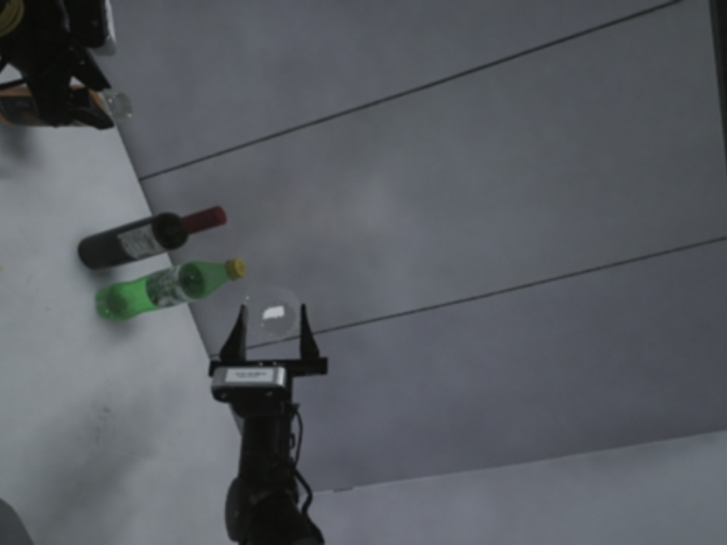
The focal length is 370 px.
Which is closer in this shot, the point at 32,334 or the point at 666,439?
the point at 32,334

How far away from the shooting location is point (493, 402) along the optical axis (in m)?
0.78

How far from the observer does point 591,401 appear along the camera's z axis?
76.0cm

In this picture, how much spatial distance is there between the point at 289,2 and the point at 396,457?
0.94 m

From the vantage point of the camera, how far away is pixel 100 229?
2.088ft

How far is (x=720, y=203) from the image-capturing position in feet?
2.11

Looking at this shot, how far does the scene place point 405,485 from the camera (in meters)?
0.85

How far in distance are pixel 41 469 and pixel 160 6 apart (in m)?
0.77

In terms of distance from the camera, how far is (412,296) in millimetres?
744

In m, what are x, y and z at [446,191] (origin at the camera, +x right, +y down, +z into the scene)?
(0.157, -0.152, 0.693)

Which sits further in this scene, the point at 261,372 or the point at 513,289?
the point at 513,289

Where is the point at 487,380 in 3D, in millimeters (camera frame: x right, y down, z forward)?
(261, 228, 772)

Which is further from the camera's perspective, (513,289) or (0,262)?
(513,289)

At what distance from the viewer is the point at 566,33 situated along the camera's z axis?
614 mm

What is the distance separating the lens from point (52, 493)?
0.46 meters

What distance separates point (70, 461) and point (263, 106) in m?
0.63

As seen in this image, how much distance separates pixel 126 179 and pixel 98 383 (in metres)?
0.39
